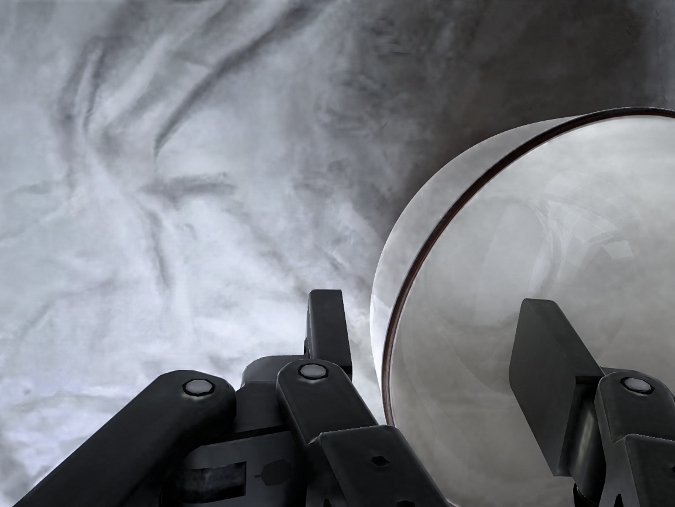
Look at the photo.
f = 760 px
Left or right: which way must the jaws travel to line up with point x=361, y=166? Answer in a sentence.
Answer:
For alignment with point x=361, y=166, the direction of travel is left.
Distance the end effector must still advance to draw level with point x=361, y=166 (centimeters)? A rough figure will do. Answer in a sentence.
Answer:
The gripper's remaining advance to be level with point x=361, y=166 is 6 cm.
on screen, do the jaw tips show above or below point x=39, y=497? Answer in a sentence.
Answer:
The jaw tips appear above point x=39, y=497 in the photo.
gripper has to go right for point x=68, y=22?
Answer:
No.
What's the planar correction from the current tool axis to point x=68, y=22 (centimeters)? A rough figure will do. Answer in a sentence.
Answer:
The alignment correction needed for point x=68, y=22 in the gripper's own frame is 8 cm to the left and 6 cm up.
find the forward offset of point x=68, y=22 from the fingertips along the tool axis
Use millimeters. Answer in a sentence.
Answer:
Ignoring sideways offset, point x=68, y=22 is ahead of the fingertips along the gripper's axis by 35 mm.
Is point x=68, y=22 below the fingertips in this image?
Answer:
No.
